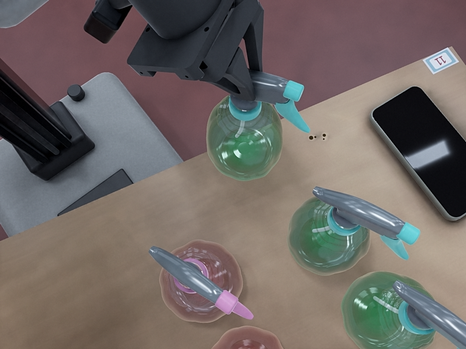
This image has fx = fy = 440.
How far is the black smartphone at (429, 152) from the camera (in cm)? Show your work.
Real span ≈ 8.0 cm
Edges: (408, 170), (457, 131)
Span in pixels = √((457 − 408)² + (170 − 131)²) = 63 px
Depth = focal length × real span / span in pixels = 440 × 8.0 / 63 = 55.9 cm
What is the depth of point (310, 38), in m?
1.46
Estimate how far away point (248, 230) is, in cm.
53.2
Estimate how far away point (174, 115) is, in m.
1.40
